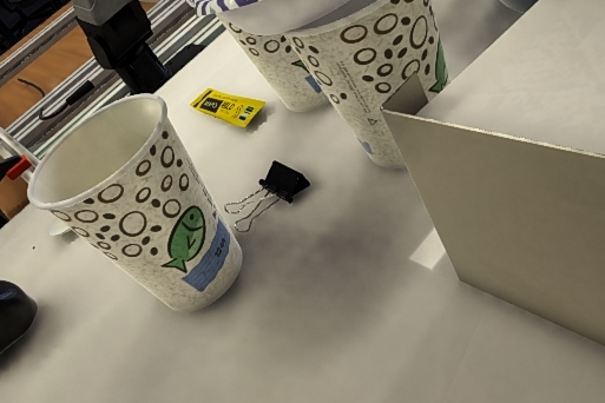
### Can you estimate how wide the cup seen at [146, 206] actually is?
7.3 centimetres

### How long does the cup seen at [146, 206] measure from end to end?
13.0 centimetres

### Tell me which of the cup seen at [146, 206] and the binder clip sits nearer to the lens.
the cup

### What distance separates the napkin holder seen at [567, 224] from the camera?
19.5 centimetres

